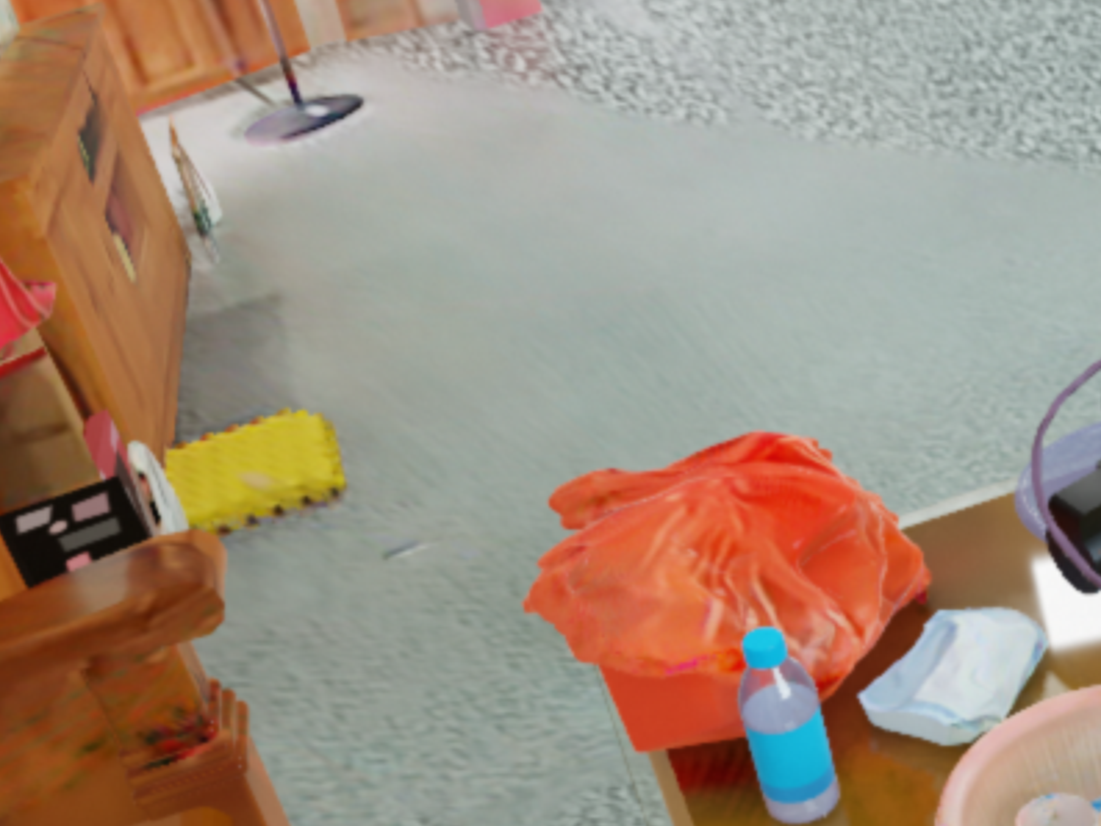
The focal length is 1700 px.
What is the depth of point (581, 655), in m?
1.299
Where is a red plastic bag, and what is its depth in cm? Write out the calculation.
Location: (725, 528)
Edges: (599, 666), (840, 474)
Size in the image = √((840 - 599)² + (666 - 474)²) = 308 px
True size ≈ 24.2 cm
Depth = focal length · true size / size in the image = 1700 · 24.2 / 308 = 133.6 cm
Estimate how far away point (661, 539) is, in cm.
133.1
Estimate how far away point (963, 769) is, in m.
1.143
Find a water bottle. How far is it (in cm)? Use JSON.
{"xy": [786, 774], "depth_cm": 125.3}
